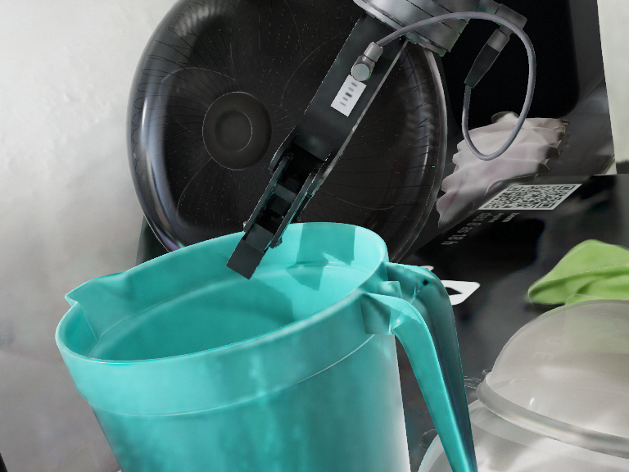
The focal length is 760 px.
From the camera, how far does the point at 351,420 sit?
31.7 cm

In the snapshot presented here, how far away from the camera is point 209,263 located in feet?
1.406

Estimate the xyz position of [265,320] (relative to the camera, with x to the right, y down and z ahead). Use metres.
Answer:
(-0.028, 0.049, 0.436)

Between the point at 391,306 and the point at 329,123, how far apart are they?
0.118 m

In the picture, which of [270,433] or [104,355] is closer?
[270,433]

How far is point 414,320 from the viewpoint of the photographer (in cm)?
30.0

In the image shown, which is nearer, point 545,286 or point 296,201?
point 296,201

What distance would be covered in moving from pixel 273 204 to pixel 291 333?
0.386 ft

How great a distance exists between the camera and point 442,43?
1.205 ft

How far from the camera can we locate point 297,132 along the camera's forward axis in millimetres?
378

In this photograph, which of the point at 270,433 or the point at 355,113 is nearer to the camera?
the point at 270,433

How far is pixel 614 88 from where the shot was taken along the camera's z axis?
3.204ft

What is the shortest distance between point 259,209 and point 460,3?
0.458 ft

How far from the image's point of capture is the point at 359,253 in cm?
39.2

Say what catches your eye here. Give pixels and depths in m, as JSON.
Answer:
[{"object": "strainer", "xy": [618, 358], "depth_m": 0.375}]

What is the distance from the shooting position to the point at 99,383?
30.3cm

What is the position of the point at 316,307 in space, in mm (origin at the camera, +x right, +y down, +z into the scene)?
(1, 40, 425)

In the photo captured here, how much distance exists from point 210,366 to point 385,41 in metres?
0.168
